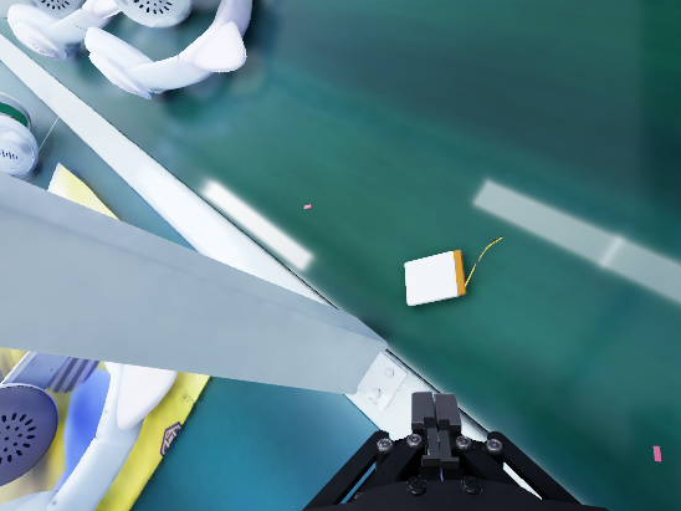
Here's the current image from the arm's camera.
Is pixel 664,289 less than 300 mm away from the gripper tips or not? Yes or no?
Yes.
Does pixel 86,478 appear on the left or right relative to the tool tip?
Left.
How far must the arm move sideways so the gripper is aligned with pixel 237,178?
Left: 174 mm.
How far do you have to raise or lower the gripper, in its own frame, to point straight at pixel 237,178?
Up: 35 mm.
Distance, please: fingertips to the white battery pack at 419,274.
132 mm.
Given the gripper's current pointing direction, how far ahead of the fingertips is pixel 86,478?
105 mm.
Should the arm shift up or down, in the image from its camera, to be aimed at pixel 86,478?
Down.
Would the gripper still be short of pixel 237,178 after advancing 600 mm in the direction it points? Yes or no?
No.
